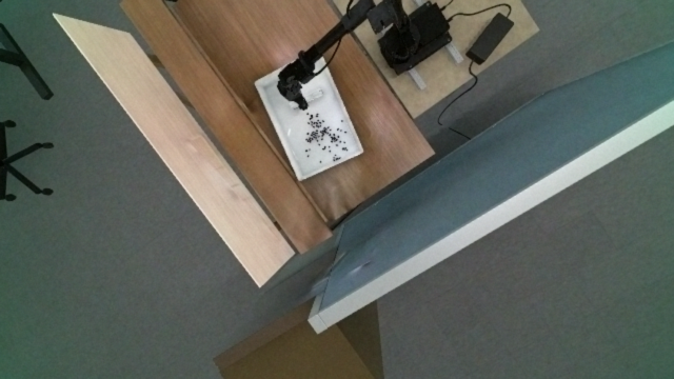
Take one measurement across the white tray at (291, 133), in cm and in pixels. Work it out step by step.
True size ≈ 25.7 cm
Opposite edges: (275, 130), (342, 100)
Size in the image = √((342 - 275)² + (130 - 100)²) = 73 px
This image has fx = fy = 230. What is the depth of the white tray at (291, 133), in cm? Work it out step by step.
Depth = focal length · true size / size in the image = 230 · 25.7 / 73 = 81.0 cm
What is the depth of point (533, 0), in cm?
137.1
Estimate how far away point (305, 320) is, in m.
0.770
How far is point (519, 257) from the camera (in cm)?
153.4
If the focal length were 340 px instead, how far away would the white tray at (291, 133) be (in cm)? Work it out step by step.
Depth = focal length · true size / size in the image = 340 · 25.7 / 73 = 119.7 cm
